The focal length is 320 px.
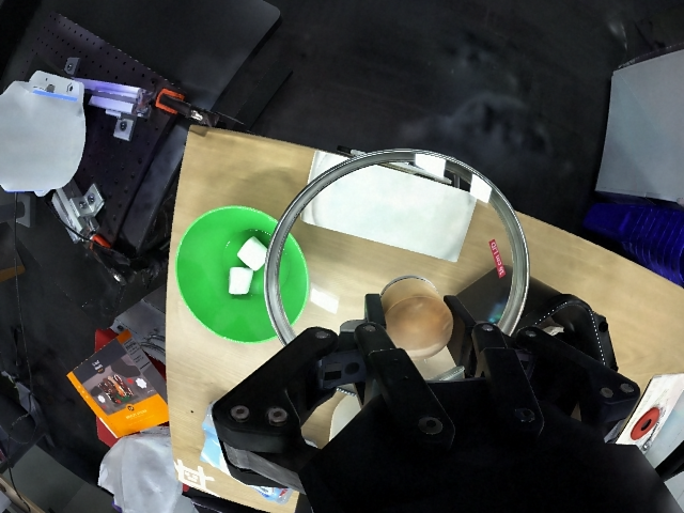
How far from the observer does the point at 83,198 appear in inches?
15.43

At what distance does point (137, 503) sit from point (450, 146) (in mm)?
1460

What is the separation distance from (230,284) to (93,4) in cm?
58.0

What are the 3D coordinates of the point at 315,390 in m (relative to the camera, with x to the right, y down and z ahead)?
(-0.010, 0.051, 0.116)

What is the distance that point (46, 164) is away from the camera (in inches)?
10.92

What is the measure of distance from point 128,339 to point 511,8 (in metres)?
1.676

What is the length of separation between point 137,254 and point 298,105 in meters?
0.801

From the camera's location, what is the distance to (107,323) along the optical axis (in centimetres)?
46.9

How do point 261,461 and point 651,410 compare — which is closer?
point 261,461

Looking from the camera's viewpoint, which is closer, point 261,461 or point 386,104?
point 261,461

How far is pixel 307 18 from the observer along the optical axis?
0.939 meters

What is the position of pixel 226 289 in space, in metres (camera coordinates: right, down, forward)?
(-0.149, 0.042, 0.394)

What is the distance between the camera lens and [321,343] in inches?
4.28

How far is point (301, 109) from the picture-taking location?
1030 millimetres

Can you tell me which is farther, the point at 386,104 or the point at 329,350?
the point at 386,104

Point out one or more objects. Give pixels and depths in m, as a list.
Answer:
- marshmallow [238, 279]: 0.376 m

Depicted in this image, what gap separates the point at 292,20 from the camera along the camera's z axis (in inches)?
37.11

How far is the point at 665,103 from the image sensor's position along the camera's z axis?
59.6cm
